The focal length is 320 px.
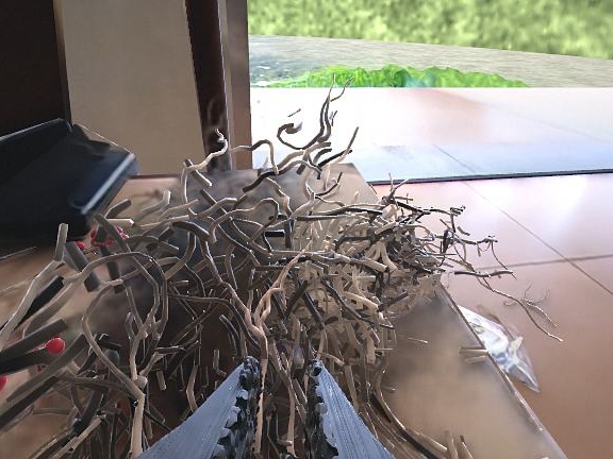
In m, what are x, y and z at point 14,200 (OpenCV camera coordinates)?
(-0.281, -0.028, 0.293)

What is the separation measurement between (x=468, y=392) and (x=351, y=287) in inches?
3.75

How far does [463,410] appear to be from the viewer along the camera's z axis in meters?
0.19

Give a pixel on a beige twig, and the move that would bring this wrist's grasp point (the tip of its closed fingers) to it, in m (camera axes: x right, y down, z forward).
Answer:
(261, 338), offset (-0.014, 0.006, 0.052)

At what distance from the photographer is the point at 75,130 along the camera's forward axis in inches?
15.47

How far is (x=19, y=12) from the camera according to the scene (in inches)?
14.94

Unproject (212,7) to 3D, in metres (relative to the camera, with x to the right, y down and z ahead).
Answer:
(-0.087, -0.204, 0.292)

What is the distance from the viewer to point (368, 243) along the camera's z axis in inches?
9.26

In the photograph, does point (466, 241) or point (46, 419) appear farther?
point (466, 241)

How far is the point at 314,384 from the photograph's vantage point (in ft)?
0.26

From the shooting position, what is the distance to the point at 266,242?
0.20 meters

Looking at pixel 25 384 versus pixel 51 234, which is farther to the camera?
pixel 51 234

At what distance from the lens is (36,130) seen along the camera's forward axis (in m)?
0.34

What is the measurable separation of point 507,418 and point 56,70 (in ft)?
1.82

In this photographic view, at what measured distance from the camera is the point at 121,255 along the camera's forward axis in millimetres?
137

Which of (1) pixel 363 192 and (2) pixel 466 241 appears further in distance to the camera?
(1) pixel 363 192

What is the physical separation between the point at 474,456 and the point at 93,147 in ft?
1.51

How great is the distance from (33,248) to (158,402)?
0.666ft
